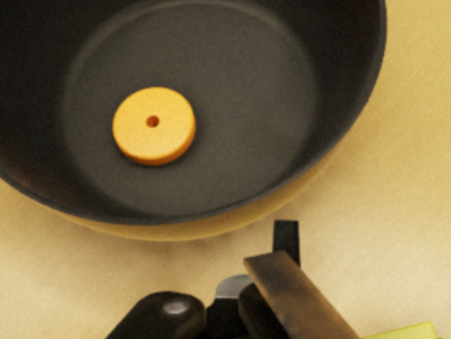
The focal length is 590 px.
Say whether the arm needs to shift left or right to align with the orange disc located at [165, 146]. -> left
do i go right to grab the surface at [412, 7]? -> yep
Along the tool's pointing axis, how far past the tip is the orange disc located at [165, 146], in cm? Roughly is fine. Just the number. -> 10
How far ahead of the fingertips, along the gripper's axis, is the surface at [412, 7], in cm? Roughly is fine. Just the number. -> 17
